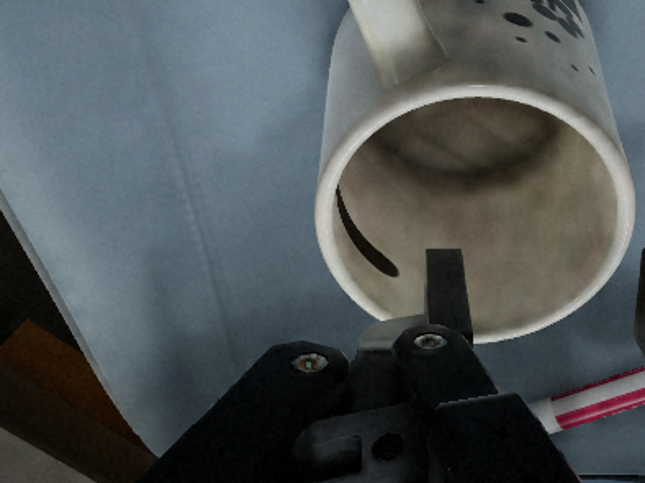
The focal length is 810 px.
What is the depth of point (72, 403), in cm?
133.3
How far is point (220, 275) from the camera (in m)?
0.35
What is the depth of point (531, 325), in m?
0.24
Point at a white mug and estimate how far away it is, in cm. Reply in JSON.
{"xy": [480, 131], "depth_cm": 31.3}
